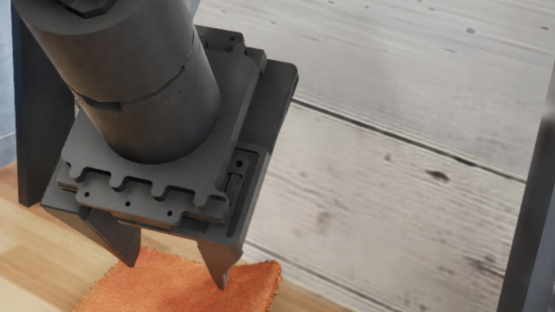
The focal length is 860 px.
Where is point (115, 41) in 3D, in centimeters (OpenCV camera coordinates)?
(-5.6, -3.9, 29.7)

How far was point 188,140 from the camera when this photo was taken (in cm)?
37.3

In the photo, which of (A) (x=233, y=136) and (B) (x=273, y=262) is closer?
(A) (x=233, y=136)

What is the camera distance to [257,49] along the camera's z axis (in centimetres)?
40.7

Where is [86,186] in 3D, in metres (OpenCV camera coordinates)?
(-0.086, 0.014, 0.387)

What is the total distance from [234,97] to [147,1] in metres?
0.104

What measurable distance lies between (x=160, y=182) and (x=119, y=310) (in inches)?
5.11

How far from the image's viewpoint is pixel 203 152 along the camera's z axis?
38.1 centimetres

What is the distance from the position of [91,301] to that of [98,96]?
0.624 feet

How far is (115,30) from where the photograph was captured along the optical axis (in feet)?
0.958

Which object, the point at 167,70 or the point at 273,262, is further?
the point at 273,262

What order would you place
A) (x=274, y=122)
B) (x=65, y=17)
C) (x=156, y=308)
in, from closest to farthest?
(x=65, y=17)
(x=274, y=122)
(x=156, y=308)

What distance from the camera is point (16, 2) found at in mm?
299

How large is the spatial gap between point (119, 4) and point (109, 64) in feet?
0.080

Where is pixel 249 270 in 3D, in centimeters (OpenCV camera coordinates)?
(-1.6, 6.7, 49.9)

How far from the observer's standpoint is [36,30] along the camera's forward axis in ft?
0.973

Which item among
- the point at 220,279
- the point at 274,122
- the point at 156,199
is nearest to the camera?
the point at 156,199

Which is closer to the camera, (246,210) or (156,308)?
(246,210)

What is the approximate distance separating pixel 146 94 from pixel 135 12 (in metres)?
0.047

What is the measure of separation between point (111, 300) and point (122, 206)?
0.121 m

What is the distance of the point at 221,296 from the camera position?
48.8 cm

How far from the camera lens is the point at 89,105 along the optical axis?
34.2 centimetres

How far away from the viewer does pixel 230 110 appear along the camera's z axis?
15.29 inches
